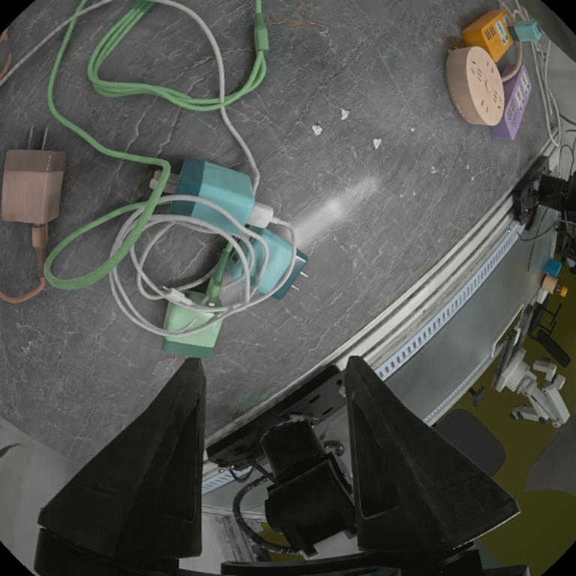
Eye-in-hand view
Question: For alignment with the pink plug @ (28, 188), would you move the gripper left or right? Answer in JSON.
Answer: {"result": "left"}

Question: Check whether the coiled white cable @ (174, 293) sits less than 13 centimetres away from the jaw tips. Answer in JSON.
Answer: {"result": true}

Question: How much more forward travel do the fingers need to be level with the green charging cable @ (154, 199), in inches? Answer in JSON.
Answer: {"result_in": 1.5}

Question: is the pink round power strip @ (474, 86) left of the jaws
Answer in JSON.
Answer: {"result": false}

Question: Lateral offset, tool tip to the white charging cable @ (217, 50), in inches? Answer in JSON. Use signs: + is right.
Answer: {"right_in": -1.2}

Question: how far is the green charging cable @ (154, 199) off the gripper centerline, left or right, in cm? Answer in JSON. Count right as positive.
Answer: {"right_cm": -4.7}

